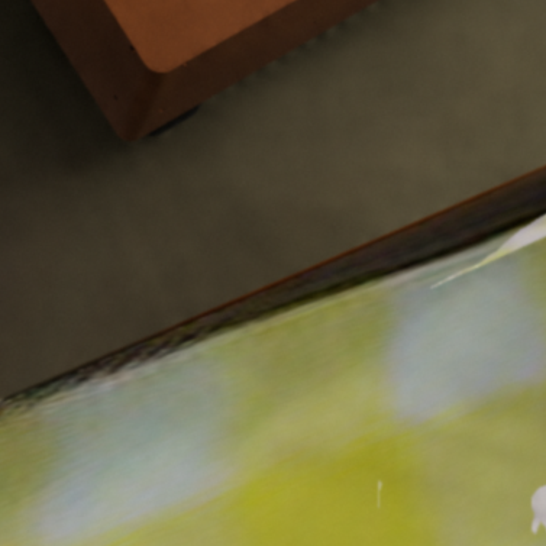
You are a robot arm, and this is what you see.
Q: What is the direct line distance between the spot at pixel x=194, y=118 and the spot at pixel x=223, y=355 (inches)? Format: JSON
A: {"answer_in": 31.3}
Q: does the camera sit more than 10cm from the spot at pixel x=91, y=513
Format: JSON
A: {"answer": true}
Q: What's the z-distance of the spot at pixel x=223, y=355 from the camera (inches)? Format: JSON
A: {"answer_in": 6.7}
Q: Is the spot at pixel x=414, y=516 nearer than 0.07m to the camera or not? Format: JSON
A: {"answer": false}
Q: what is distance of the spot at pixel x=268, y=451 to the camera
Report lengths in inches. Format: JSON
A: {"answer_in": 6.6}
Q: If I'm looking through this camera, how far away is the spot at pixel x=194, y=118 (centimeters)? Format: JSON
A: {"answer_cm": 94.8}
